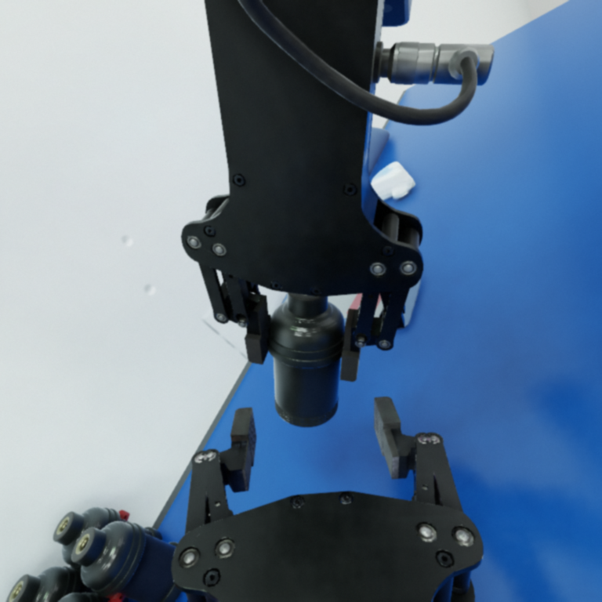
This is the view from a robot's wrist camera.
If I'm looking through this camera, how far away is the point at (509, 588)? Measure in centimetres.
=> 15.8 cm
Camera distance of the point at (243, 506)? Measure in centimetres.
=> 27.4 cm
Let me know the depth of the point at (196, 567). Measure in centimetres.
=> 10.6 cm
